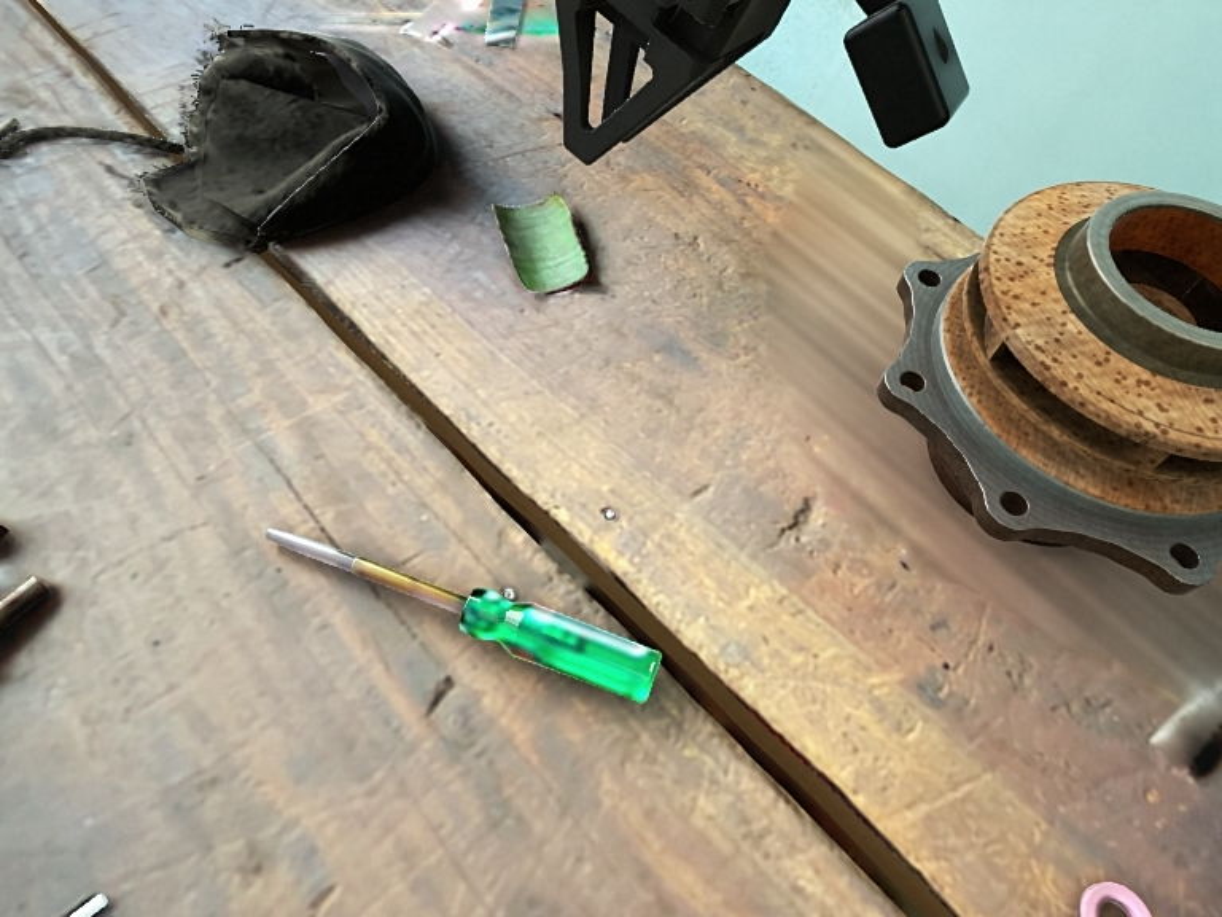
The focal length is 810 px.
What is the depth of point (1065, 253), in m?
0.323
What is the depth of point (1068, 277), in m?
0.315
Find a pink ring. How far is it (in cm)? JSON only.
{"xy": [1125, 903], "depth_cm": 30.9}
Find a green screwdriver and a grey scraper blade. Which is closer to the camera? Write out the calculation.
Green screwdriver: at (490, 615), depth ≈ 33.6 cm
Grey scraper blade: at (506, 31), depth ≈ 58.8 cm
Compare the depths: 33.6 < 58.8
Closer: green screwdriver
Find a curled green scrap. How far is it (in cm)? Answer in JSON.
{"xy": [533, 252], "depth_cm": 47.6}
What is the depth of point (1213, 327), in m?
0.343
